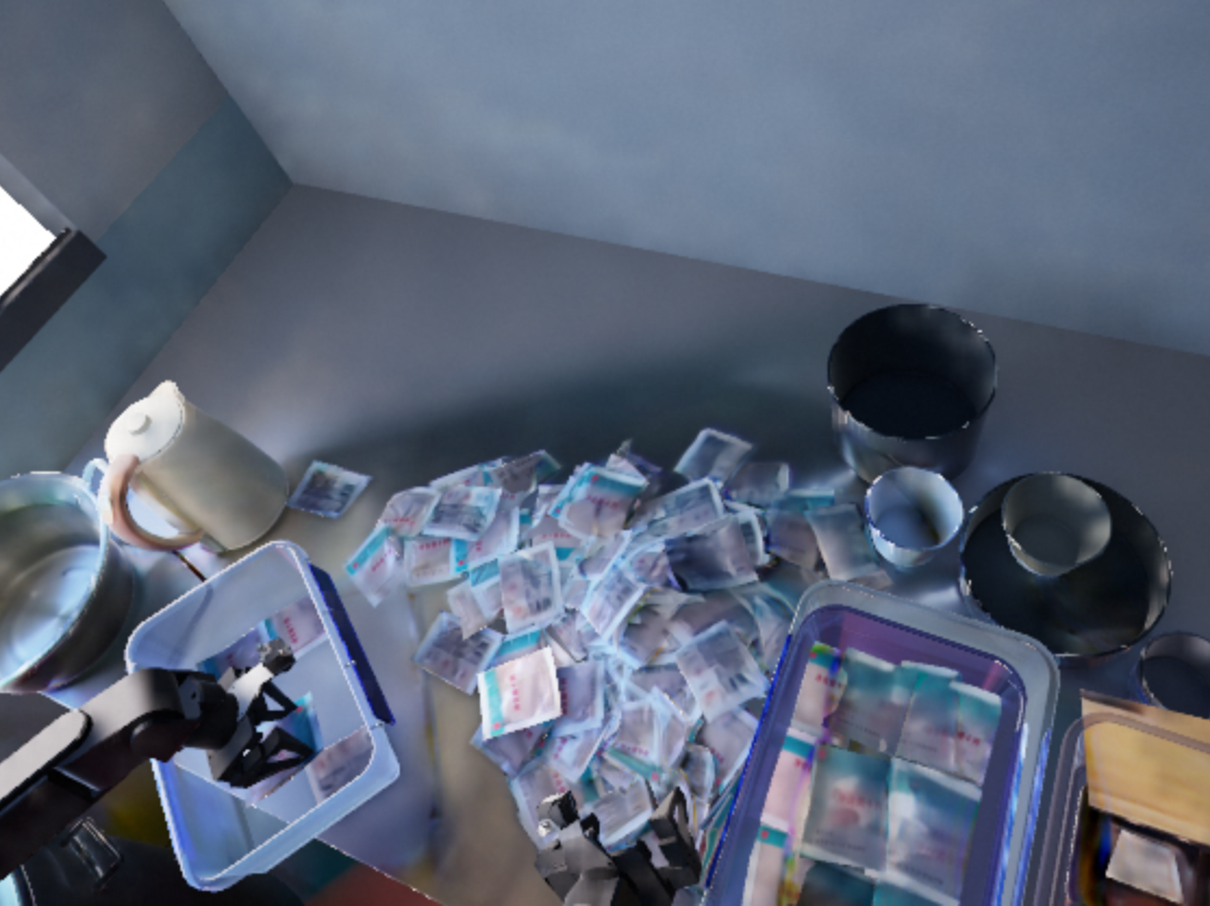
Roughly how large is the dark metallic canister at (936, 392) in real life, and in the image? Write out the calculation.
True size ≈ 21.5 cm
Opposite edges: (830, 395), (994, 391)
Size in pixels = √((994 - 830)² + (395 - 391)²) = 164 px
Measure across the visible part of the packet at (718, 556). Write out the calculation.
True size ≈ 9.9 cm
Opposite edges: (673, 571), (747, 548)
Size in pixels = √((747 - 673)² + (571 - 548)²) = 77 px
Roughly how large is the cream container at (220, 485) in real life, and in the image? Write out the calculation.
True size ≈ 24.9 cm
Opposite edges: (109, 432), (253, 540)
Size in pixels = √((253 - 109)² + (540 - 432)²) = 180 px
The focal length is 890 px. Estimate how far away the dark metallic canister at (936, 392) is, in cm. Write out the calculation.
Depth = focal length × true size / size in pixels = 890 × 21.5 / 164 = 116.7 cm
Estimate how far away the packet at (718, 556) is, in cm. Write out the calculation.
Depth = focal length × true size / size in pixels = 890 × 9.9 / 77 = 114.4 cm
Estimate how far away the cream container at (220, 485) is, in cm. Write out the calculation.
Depth = focal length × true size / size in pixels = 890 × 24.9 / 180 = 123.1 cm
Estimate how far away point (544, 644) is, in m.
1.137
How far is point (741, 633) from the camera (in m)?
1.070
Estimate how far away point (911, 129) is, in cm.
110.0
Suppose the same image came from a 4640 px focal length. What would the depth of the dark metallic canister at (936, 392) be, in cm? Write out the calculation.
Depth = focal length × true size / size in pixels = 4640 × 21.5 / 164 = 608.3 cm
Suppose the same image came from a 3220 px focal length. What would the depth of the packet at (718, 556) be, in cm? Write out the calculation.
Depth = focal length × true size / size in pixels = 3220 × 9.9 / 77 = 414.0 cm
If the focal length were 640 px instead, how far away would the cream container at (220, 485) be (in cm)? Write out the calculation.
Depth = focal length × true size / size in pixels = 640 × 24.9 / 180 = 88.5 cm
